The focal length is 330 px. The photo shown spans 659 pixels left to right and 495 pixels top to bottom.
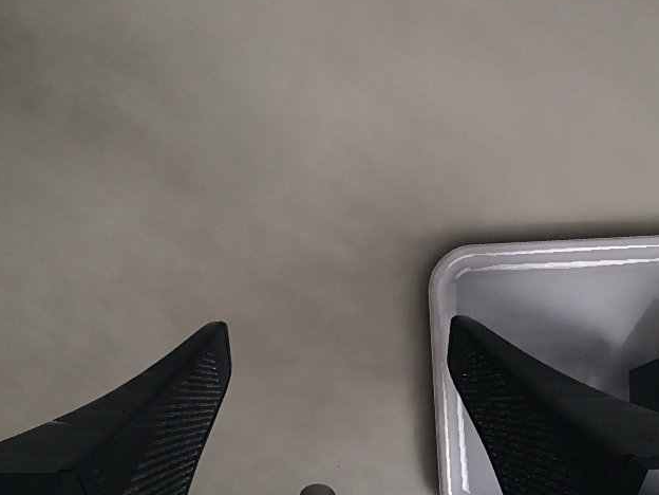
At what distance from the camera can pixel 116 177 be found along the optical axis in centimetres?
24.2

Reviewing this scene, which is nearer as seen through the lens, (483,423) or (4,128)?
(483,423)

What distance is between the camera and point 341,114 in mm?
238

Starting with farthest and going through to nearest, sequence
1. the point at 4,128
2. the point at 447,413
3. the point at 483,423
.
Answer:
the point at 4,128
the point at 447,413
the point at 483,423

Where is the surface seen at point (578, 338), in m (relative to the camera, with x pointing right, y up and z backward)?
(0.176, -0.064, -0.230)

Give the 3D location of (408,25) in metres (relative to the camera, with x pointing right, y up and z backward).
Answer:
(0.058, 0.164, -0.237)

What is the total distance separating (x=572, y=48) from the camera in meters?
0.23

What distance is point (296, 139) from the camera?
23.9cm

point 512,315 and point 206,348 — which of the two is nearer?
point 206,348

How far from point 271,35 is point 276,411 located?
0.28 metres

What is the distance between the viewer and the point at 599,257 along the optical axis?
22.6 centimetres

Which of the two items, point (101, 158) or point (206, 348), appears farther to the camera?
point (101, 158)

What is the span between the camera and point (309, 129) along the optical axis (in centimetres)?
23.9

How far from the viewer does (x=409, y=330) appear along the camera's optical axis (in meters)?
0.24

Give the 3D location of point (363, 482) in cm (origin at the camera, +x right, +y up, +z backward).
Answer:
(2.5, -16.8, -23.7)

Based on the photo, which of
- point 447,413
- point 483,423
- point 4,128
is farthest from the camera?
point 4,128

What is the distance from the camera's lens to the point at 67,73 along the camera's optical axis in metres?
0.24

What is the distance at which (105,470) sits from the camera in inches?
2.27

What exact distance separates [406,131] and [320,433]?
22.7 cm

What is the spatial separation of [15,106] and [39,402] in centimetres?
21.8

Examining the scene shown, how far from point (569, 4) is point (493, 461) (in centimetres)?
30.7

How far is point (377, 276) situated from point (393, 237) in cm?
3.1

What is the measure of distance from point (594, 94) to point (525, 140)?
0.06 meters
